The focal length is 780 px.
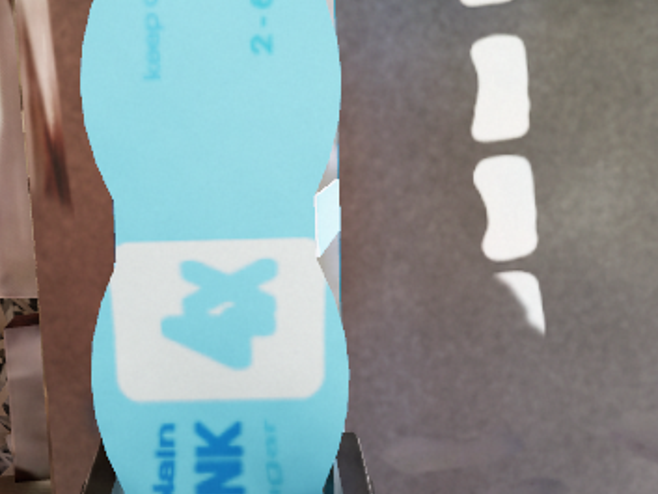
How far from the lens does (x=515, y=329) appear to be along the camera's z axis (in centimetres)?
44.5

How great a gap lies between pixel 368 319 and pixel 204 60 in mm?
286

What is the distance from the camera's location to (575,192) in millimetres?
433

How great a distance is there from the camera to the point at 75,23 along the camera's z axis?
14.99 inches

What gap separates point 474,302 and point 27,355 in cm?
29.4

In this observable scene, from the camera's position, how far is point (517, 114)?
1.378ft

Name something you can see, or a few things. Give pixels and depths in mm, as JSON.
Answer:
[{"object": "blue yoghurt pack", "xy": [202, 377], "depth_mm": 173}]

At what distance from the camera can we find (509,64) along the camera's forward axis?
414 mm

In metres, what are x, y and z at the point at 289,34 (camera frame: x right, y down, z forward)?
(-0.008, -0.045, 0.162)

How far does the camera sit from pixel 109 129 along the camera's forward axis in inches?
6.39

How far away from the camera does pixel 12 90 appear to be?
0.47 m

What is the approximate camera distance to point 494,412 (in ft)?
1.49

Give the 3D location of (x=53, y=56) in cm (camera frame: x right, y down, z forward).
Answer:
(-14.2, -9.8, 38.3)
